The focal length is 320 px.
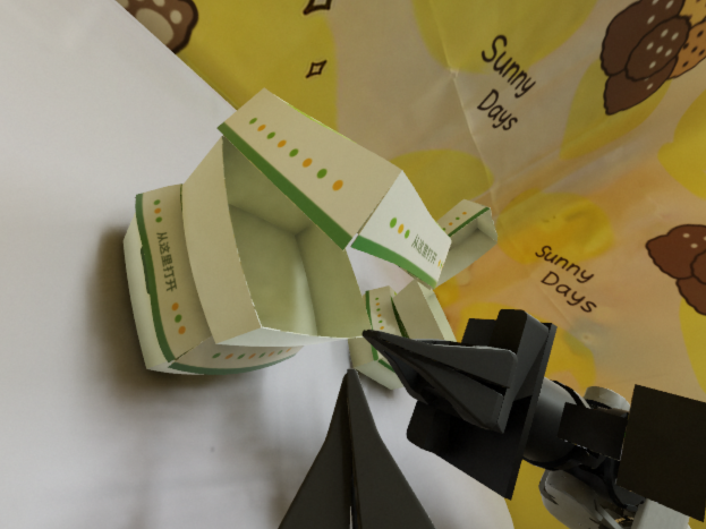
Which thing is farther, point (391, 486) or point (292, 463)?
point (292, 463)

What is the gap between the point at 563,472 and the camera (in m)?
0.24

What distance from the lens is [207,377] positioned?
0.746 feet

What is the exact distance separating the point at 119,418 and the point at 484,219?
0.42 meters

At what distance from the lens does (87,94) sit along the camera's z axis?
26.2 cm

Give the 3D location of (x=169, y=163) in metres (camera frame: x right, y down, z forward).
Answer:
(-0.170, -0.092, 0.302)

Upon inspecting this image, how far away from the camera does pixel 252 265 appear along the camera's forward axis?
0.685ft

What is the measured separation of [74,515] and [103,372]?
2.67 inches

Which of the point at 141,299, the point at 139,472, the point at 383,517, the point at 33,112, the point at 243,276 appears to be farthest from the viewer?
the point at 33,112

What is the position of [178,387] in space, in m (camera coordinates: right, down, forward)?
(-0.116, 0.083, 0.206)

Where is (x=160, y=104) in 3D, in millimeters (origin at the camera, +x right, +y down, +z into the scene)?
(-194, -159, 332)

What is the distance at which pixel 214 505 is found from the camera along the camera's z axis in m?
0.19

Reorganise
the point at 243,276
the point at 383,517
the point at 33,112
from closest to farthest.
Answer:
the point at 383,517
the point at 243,276
the point at 33,112

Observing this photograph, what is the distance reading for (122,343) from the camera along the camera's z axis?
0.19m

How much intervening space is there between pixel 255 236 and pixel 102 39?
26.1cm

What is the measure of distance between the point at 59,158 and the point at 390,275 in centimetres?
57.6

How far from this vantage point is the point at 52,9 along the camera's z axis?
0.28m

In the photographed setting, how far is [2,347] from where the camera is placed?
14.7 cm

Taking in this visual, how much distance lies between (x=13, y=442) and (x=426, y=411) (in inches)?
8.50

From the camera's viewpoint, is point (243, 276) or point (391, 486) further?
point (243, 276)

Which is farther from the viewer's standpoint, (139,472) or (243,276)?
(139,472)

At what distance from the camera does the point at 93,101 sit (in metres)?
0.26

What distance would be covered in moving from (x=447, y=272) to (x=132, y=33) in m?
0.48
